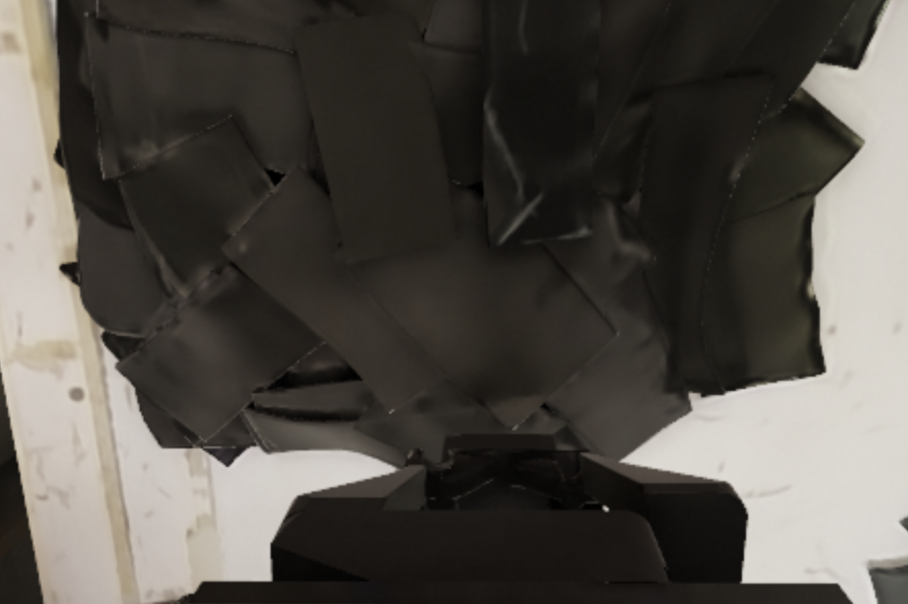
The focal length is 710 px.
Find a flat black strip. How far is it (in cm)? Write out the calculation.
Position in the image: (386, 121)
Edge pixels: (353, 18), (403, 251)
Apparent size = sqrt((403 - 353)**2 + (251 - 18)**2) = 238 px
True size ~ 8.6 cm
Distance = focal length * true size / apparent size = 710 * 8.6 / 238 = 25.7 cm
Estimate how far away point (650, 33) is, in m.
0.284
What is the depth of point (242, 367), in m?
0.318
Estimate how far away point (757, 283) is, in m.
0.331
